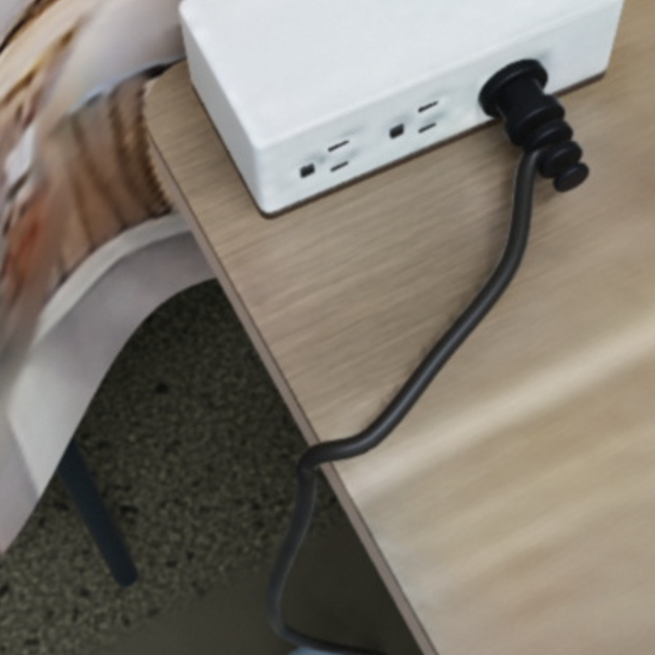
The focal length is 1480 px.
> does the spot at pixel [222, 533] exceed 60 centimetres in distance from the camera
Yes.
> What depth does the camera see the spot at pixel [626, 266] at? Roughly is fine. Spell it out.
Forty-nine centimetres.
> how far is it the spot at pixel [626, 266] to the spot at pixel [383, 613]
Roughly is fine. Spell it out.
Eighty-seven centimetres.
> How far is the white power strip box @ [363, 67] from the spot at pixel [39, 601]? Roughly is fine. Spell it out.
Ninety-five centimetres.
> Determine the distance from the spot at pixel [336, 186] to the spot at pixel [594, 133]. Roughly is fine. Spell it out.
Nine centimetres.
> How far is the white power strip box @ [363, 67] from me, looking through this camera? Roughly is fine. Spell it out.
Forty-seven centimetres.
> I'd like the distance from the camera to the spot at pixel [603, 216]. Roughly is fine. Spell it out.
Fifty centimetres.
> how far apart the spot at pixel [222, 533] and the spot at pixel [603, 216]
Roughly is fine. Spell it out.
Ninety centimetres.
